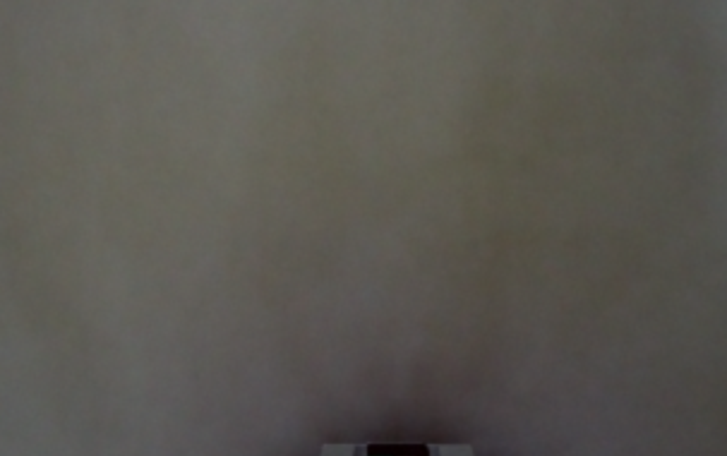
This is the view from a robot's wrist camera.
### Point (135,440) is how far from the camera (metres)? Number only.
0.174

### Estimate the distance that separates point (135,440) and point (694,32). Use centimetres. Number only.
12.7

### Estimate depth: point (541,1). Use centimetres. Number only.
18.9

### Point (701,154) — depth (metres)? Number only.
0.181

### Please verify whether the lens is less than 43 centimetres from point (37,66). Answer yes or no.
Yes

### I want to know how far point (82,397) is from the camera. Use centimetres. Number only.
17.5

